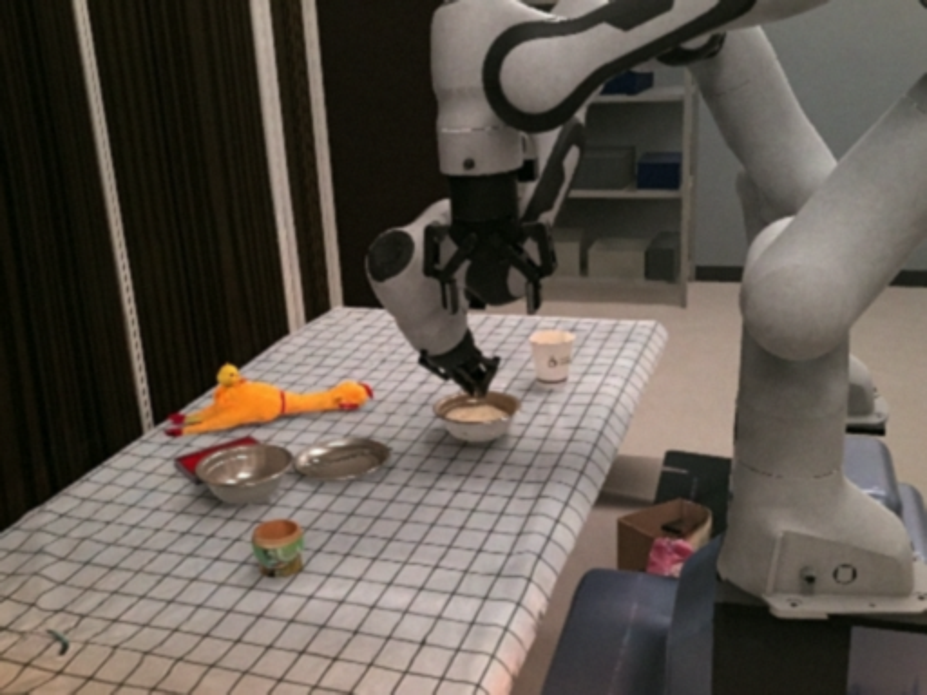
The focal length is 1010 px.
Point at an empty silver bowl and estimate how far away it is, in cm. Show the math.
Pixel: (234, 475)
Edges: (194, 473), (284, 473)
Apparent size = 284 - 194 = 90 px
Actual size ≈ 12.3 cm
Depth = focal length · actual size / apparent size = 1010 · 12.3 / 90 = 138.0 cm
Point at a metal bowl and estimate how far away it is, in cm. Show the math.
Pixel: (480, 429)
Edges: (438, 416), (513, 416)
Apparent size = 513 - 438 = 75 px
Actual size ≈ 11.2 cm
Depth = focal length · actual size / apparent size = 1010 · 11.2 / 75 = 150.8 cm
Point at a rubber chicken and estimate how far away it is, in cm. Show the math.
Pixel: (268, 400)
Edges: (264, 383), (269, 419)
Apparent size = √((269 - 264)² + (419 - 383)²) = 36 px
Actual size ≈ 5.8 cm
Depth = focal length · actual size / apparent size = 1010 · 5.8 / 36 = 162.7 cm
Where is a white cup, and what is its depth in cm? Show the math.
Pixel: (547, 366)
Edges: (552, 329), (552, 389)
Apparent size = 389 - 329 = 60 px
Actual size ≈ 10.6 cm
Depth = focal length · actual size / apparent size = 1010 · 10.6 / 60 = 178.4 cm
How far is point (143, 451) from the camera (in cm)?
154.1
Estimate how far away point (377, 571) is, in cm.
117.9
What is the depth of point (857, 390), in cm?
148.9
